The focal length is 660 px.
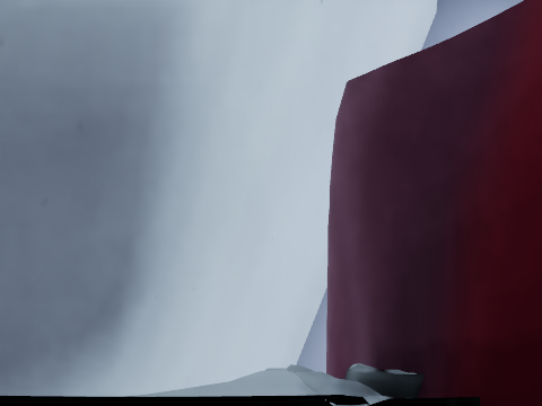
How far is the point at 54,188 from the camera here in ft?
0.763

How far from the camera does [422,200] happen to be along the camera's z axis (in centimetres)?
5.8

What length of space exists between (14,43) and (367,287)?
0.147 metres

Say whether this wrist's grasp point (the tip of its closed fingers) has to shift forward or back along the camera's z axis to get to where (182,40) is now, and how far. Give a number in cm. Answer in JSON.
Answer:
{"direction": "forward", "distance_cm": 20.4}

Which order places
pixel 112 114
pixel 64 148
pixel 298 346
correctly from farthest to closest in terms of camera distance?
pixel 298 346, pixel 112 114, pixel 64 148

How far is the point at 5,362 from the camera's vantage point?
23.8 cm

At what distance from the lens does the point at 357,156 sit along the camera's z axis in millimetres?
104

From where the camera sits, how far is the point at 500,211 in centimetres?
3.5

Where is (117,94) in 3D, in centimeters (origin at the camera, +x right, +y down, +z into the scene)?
(-5.9, -4.2, 25.1)

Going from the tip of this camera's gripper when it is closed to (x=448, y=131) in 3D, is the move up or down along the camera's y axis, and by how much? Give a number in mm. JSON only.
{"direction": "up", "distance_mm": 24}

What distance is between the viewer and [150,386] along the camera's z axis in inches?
14.88

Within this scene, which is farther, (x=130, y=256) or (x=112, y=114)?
(x=130, y=256)

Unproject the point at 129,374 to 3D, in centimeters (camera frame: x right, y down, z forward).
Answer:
(-7.5, 9.1, 34.5)

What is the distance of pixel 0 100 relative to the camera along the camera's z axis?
19.4 cm

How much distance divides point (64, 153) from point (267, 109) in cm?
19.6

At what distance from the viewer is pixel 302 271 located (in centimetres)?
64.9

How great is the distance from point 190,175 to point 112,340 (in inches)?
3.54

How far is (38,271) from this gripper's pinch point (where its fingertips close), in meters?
0.184

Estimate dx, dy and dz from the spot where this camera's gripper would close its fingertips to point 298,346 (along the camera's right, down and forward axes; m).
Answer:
(0.025, 0.147, 0.681)

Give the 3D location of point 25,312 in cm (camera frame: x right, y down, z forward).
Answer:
(-9.1, 4.1, 24.0)

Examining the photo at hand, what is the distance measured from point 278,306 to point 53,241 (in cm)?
38.1

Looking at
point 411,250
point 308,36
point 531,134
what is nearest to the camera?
point 531,134

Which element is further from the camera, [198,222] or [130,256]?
[198,222]

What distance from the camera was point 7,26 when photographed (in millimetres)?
187

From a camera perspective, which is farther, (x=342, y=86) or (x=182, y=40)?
(x=342, y=86)

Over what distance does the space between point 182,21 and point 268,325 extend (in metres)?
0.367
